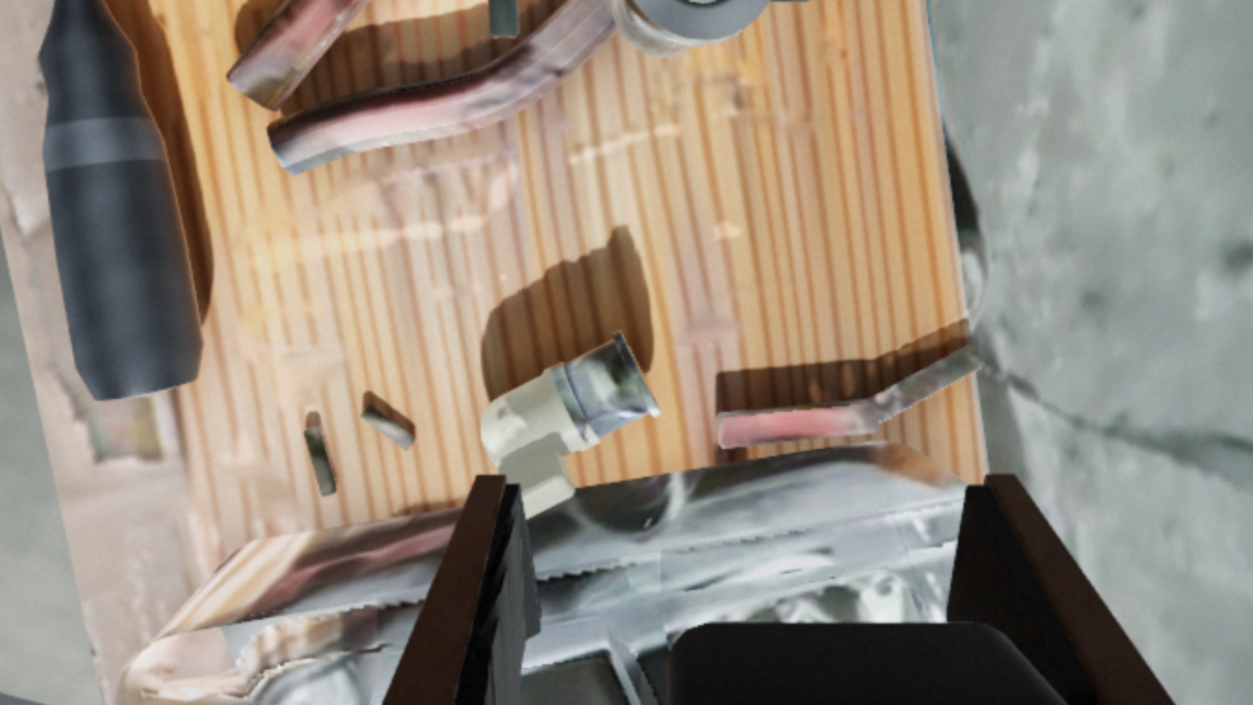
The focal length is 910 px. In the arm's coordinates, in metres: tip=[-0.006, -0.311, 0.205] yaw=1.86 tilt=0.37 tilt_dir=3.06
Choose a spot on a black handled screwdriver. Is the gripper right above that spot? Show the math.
Black handled screwdriver: pixel (119, 164)
Spot straight below the gripper: (646, 379)
Error right in the picture ≈ -0.122 m
Error up in the picture ≈ 0.058 m
Picture right, in the arm's axes = (cos(yaw), sin(yaw)) = (cos(1.86), sin(1.86)) = (-0.285, 0.958)
Picture up, in the arm's axes = (-sin(yaw), cos(yaw)) = (-0.958, -0.285)
Move = error right · picture right + error up · picture up = -0.122 · (-0.285, 0.958) + 0.058 · (-0.958, -0.285) = (-0.021, -0.133) m
New position = tip + move = (-0.006, -0.311) + (-0.021, -0.133) = (-0.027, -0.444) m
Length of the move = √((-0.021)² + (-0.133)²) = 0.135 m
Lined up (within 0.02 m)? 0.135 ≥ 0.02, so no
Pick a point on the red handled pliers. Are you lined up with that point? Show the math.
Red handled pliers: pixel (385, 127)
Spot straight below the gripper: (646, 379)
Error right in the picture ≈ -0.065 m
Error up in the picture ≈ 0.067 m
Picture right, in the arm's axes = (cos(yaw), sin(yaw)) = (cos(1.86), sin(1.86)) = (-0.285, 0.958)
Picture up, in the arm's axes = (-sin(yaw), cos(yaw)) = (-0.958, -0.285)
Move = error right · picture right + error up · picture up = -0.065 · (-0.285, 0.958) + 0.067 · (-0.958, -0.285) = (-0.046, -0.081) m
New position = tip + move = (-0.006, -0.311) + (-0.046, -0.081) = (-0.052, -0.392) m
Length of the move = √((-0.046)² + (-0.081)²) = 0.093 m
Lined up (within 0.02 m)? 0.093 ≥ 0.02, so no
